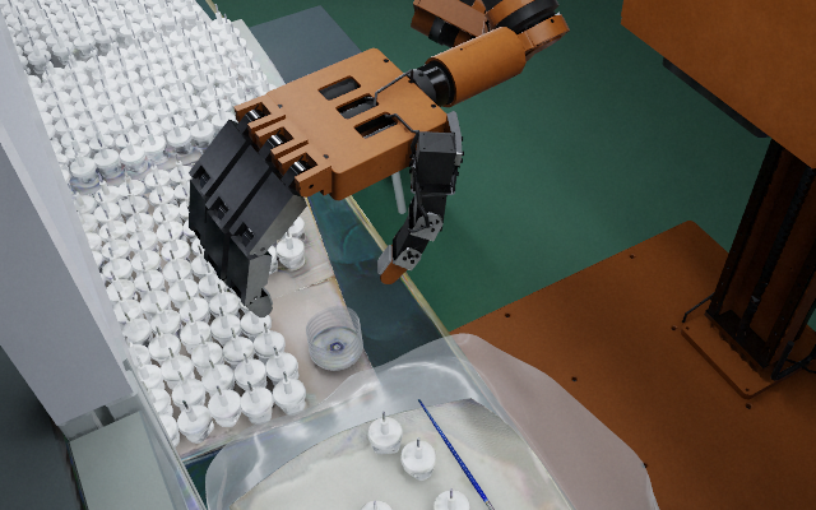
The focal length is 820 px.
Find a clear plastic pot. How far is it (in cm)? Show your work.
Location: (328, 332)
Edge pixels: (329, 307), (339, 369)
Apparent span = sqrt((339 - 329)^2 + (369 - 307)^2) = 63 px
Real span ≈ 7.3 cm
Depth = focal length * real span / apparent span = 820 * 7.3 / 63 = 95.0 cm
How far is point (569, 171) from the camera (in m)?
2.222
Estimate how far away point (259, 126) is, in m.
0.699
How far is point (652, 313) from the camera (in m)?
1.510
